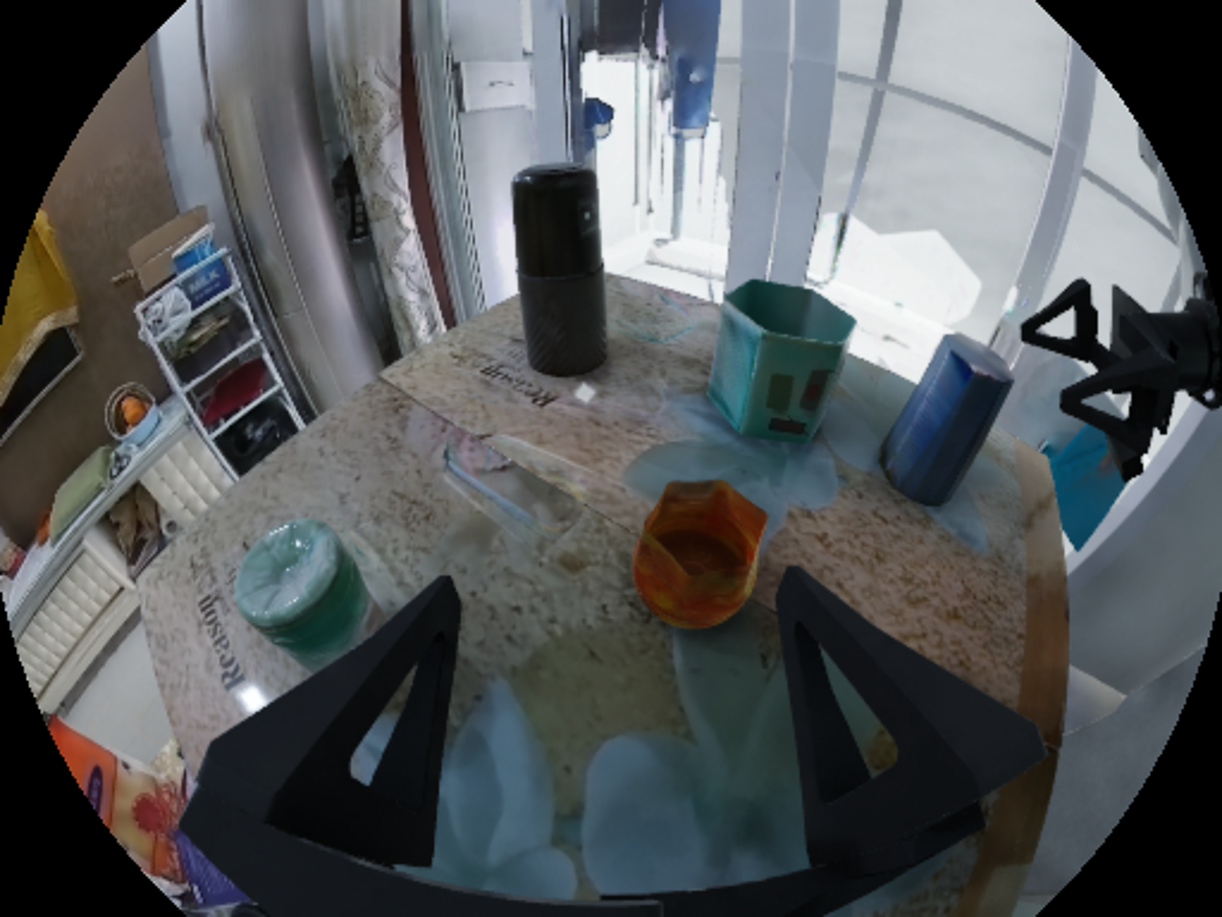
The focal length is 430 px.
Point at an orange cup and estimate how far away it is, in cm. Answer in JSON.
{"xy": [702, 543], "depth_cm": 25.6}
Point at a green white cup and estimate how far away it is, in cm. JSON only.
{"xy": [316, 588], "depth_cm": 14.6}
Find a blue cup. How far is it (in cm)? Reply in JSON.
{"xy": [953, 416], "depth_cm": 22.4}
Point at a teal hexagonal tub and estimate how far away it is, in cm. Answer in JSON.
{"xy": [781, 373], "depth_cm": 27.7}
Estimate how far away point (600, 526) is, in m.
0.268
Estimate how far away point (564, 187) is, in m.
0.265
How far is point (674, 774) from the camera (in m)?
0.164
